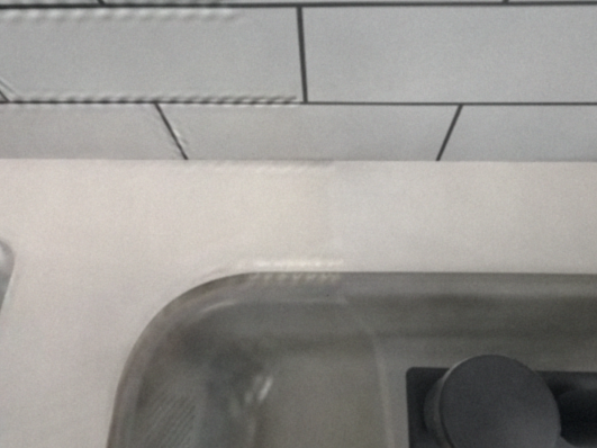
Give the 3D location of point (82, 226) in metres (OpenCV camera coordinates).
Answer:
(-0.082, 0.001, 0.175)

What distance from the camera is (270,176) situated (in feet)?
0.587

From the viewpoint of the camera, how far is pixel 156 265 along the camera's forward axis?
6.58 inches

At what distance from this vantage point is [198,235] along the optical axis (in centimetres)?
17.1

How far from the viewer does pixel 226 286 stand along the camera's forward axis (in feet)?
0.512

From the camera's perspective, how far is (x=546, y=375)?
13.8 centimetres

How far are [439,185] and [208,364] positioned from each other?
0.119 meters

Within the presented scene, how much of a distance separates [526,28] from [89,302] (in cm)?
16.1

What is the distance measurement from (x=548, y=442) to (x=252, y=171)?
12.9 cm

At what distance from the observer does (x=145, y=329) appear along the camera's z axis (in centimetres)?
15.3

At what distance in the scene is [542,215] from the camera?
0.166 meters

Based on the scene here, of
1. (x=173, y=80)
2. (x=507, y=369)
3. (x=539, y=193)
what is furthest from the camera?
(x=539, y=193)

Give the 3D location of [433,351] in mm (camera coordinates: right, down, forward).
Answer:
(59, 56, 197)

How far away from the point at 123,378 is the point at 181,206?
0.065m

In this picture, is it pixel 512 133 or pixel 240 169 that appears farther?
pixel 240 169

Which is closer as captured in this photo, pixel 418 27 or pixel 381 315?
pixel 418 27

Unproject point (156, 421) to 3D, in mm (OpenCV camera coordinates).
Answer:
(-48, 67, 155)

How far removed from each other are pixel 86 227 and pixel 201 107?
67mm

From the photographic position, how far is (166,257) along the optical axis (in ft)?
0.552

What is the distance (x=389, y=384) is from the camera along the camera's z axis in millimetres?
195

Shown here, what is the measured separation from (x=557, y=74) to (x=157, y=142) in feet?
0.445

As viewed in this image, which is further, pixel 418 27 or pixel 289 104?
pixel 289 104

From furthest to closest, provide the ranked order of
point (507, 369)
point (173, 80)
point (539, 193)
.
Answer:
1. point (539, 193)
2. point (173, 80)
3. point (507, 369)
